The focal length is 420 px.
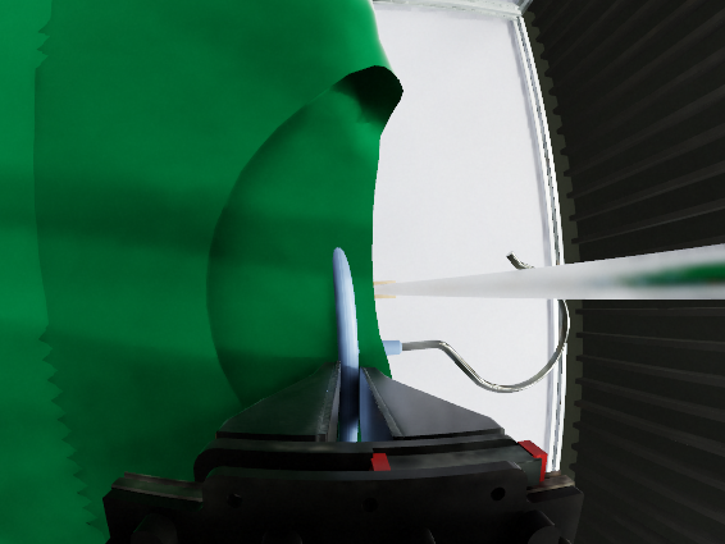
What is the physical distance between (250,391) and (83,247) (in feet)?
0.250

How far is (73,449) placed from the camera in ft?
0.398

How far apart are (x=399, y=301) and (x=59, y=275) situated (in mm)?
597

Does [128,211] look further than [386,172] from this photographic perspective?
No

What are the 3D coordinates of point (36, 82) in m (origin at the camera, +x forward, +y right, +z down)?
(0.106, -0.113, -0.066)

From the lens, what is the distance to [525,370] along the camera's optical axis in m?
0.710

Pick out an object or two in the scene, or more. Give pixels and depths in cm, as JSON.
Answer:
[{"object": "light blue hanger", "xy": [346, 280], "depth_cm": 14.0}]

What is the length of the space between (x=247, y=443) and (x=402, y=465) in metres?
0.027

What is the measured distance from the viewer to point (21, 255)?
0.110 metres

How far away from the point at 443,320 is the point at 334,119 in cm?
59.7

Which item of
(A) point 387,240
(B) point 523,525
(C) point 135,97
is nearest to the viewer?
(B) point 523,525

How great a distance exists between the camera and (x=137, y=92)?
108 mm

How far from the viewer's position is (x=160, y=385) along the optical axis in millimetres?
120

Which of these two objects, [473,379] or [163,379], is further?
[473,379]

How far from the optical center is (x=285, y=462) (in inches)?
2.59

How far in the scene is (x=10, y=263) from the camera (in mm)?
109

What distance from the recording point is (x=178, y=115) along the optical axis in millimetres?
109

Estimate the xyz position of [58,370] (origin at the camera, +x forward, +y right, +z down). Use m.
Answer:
(0.118, -0.105, 0.036)
